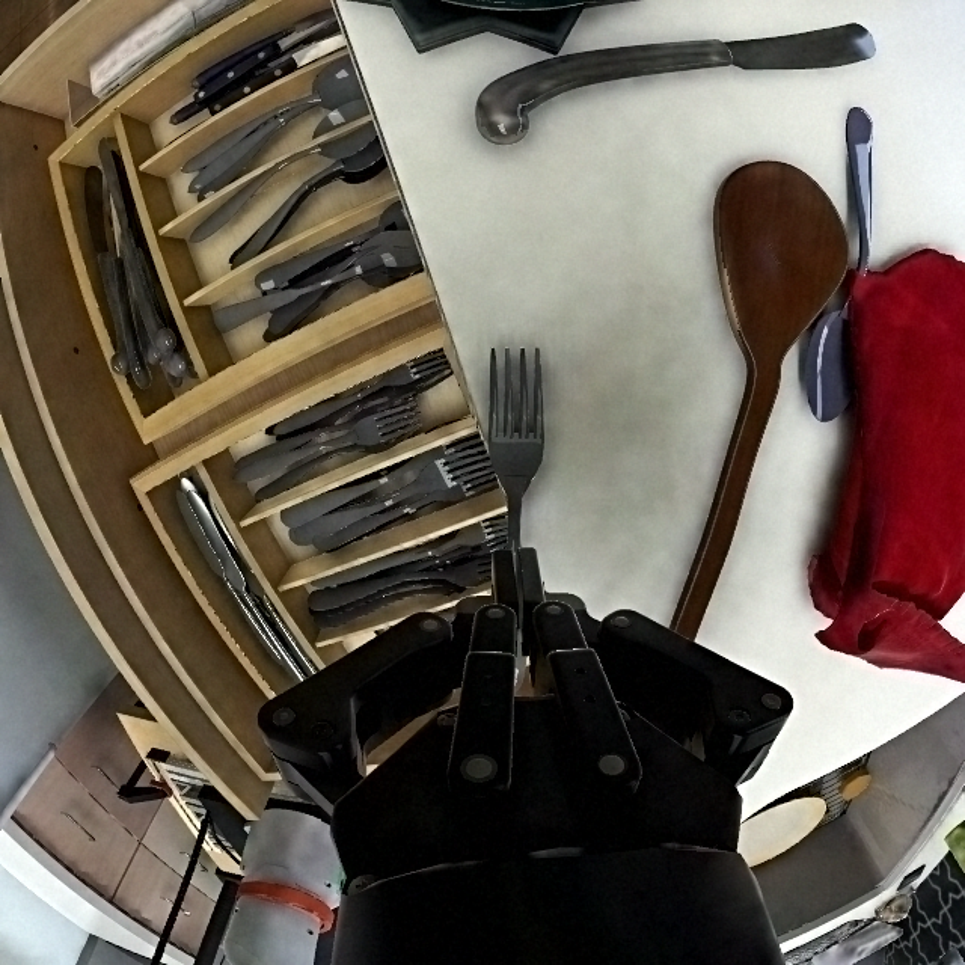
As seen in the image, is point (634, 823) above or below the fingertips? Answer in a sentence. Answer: Point (634, 823) appears below the fingertips in the image.
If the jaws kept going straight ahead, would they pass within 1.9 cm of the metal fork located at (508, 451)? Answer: no
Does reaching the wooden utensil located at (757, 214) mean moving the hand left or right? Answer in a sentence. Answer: To bring the tool in line with the wooden utensil located at (757, 214), nudge it right.
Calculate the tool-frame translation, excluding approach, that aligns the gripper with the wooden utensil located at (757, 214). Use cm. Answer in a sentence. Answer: The sideways and vertical offset from the gripper's axis to the wooden utensil located at (757, 214) is 10.1 cm right and 14.0 cm up.
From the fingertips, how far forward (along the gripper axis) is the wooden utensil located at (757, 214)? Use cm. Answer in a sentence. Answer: Counting only the direction the gripper points, the wooden utensil located at (757, 214) is ahead of the jaw tips by 3.3 cm.
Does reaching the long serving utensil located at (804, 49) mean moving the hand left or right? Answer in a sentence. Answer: In this image, the long serving utensil located at (804, 49) sits on the gripper's right.
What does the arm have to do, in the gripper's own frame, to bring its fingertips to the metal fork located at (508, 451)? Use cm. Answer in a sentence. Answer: In the end effector's own frame, reaching the metal fork located at (508, 451) takes a move of 0.1 cm left, 3.5 cm up and 3.4 cm forward.
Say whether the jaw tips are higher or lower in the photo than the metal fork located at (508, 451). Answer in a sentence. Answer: The jaw tips are lower in the photo.
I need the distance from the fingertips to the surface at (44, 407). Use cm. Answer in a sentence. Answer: The distance from the fingertips to the surface at (44, 407) is 39.4 cm.
